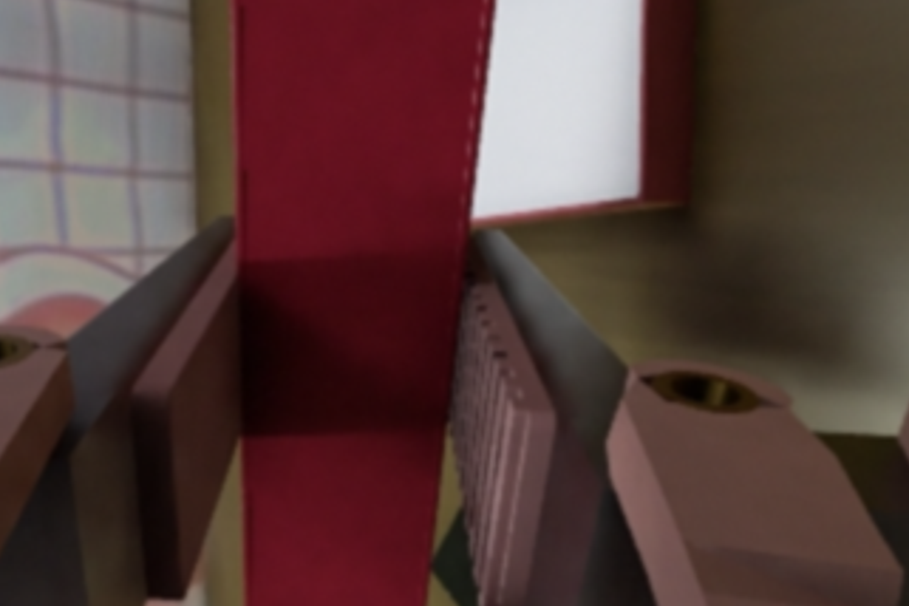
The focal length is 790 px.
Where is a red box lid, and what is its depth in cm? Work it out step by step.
Position in the image: (315, 128)
Edge pixels: (237, 286), (461, 297)
Apparent size = √((461 − 237)² + (297 − 286)²) = 224 px
Actual size ≈ 2.4 cm
Distance from the camera = focal length × actual size / apparent size = 790 × 2.4 / 224 = 8.5 cm
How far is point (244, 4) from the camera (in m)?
0.073
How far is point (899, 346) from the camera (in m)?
0.173
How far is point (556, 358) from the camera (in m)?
0.064
